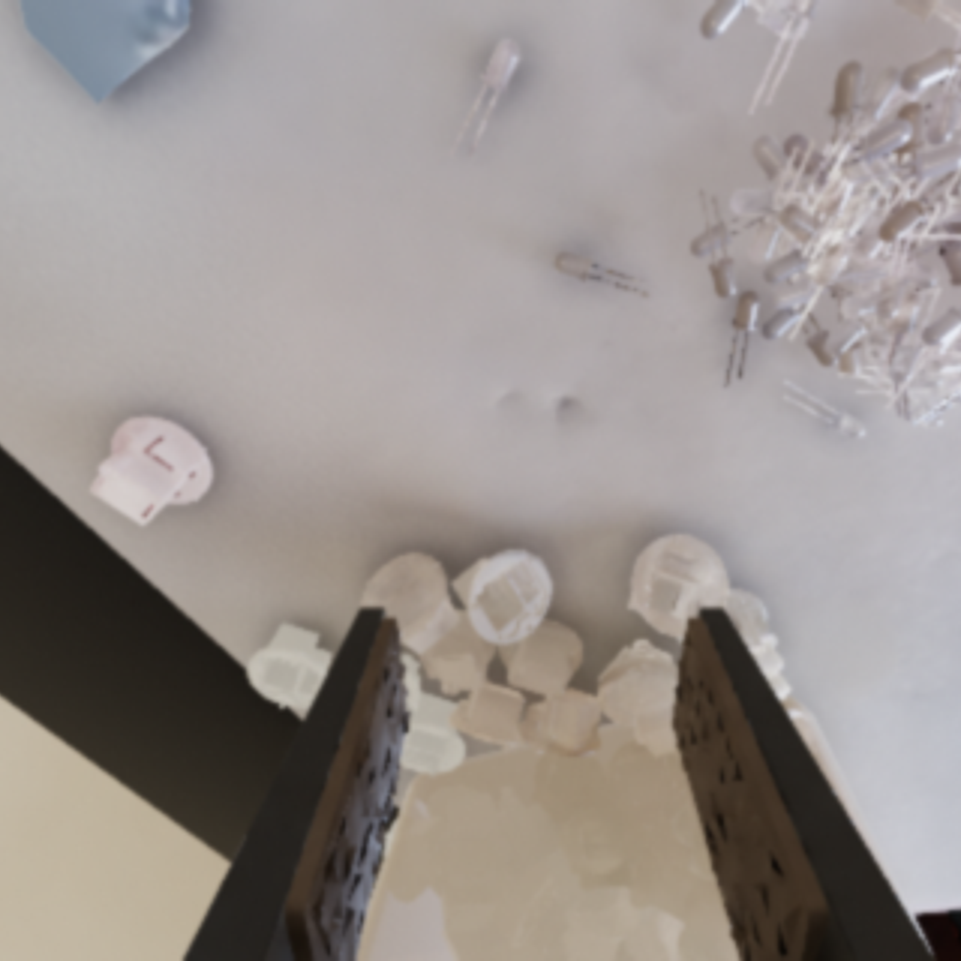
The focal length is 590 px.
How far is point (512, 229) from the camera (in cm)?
14.1
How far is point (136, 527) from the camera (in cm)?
19.9
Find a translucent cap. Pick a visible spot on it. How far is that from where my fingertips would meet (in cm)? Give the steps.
Where the fingertips would meet: at (541, 673), depth ≈ 10.1 cm
Translucent cap: at (494, 599), depth ≈ 19.4 cm
Forward = object depth - fingertip depth = 19.4 - 10.1 = 9.3 cm
Right of the fingertips ≈ -1.3 cm
Down from the fingertips ≈ 0.6 cm
Straight-line distance = √(forward² + right² + down²) = √(9.3² + (-1.3)² + 0.6²) = 9.4 cm
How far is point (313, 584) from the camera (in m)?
0.206
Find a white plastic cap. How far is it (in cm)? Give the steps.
Position in the image: (154, 475)
Edges: (132, 518), (178, 426)
Apparent span = √((178 - 132)² + (518 - 426)²) = 103 px
True span ≈ 3.0 cm
Depth = focal length × true span / apparent span = 590 × 3.0 / 103 = 17.2 cm
